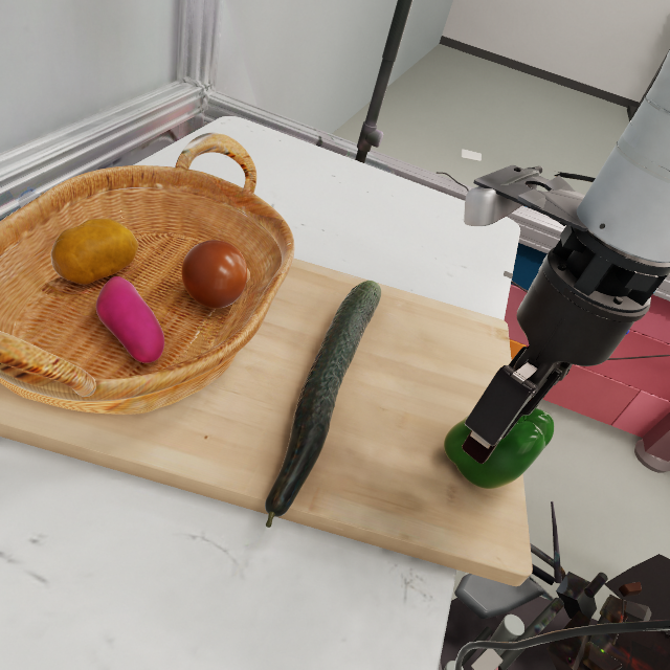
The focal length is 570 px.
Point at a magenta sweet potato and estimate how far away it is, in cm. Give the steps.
Pixel: (146, 328)
Opposite edges: (114, 335), (148, 306)
Size in pixels = √((148 − 114)² + (335 − 306)²) = 45 px
Actual size ≈ 4.4 cm
Depth = focal length × actual size ÷ size in pixels = 570 × 4.4 ÷ 45 = 55.7 cm
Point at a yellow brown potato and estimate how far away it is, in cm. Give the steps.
Pixel: (75, 249)
Opposite edges: (53, 268), (131, 233)
Size in pixels = √((131 − 53)² + (268 − 233)²) = 85 px
Actual size ≈ 8.5 cm
Depth = focal length × actual size ÷ size in pixels = 570 × 8.5 ÷ 85 = 57.0 cm
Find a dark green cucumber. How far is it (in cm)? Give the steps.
Pixel: (321, 404)
Opposite edges: (299, 396), (333, 409)
Size in pixels = √((333 − 299)² + (409 − 396)²) = 36 px
Actual size ≈ 3.4 cm
Depth = focal length × actual size ÷ size in pixels = 570 × 3.4 ÷ 36 = 53.8 cm
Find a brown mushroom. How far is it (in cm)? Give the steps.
Pixel: (217, 280)
Opposite edges: (190, 249), (238, 297)
Size in pixels = √((238 − 190)² + (297 − 249)²) = 68 px
Actual size ≈ 7.0 cm
Depth = focal length × actual size ÷ size in pixels = 570 × 7.0 ÷ 68 = 58.7 cm
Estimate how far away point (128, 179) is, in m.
0.662
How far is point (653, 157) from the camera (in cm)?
32.3
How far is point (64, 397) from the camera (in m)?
0.426
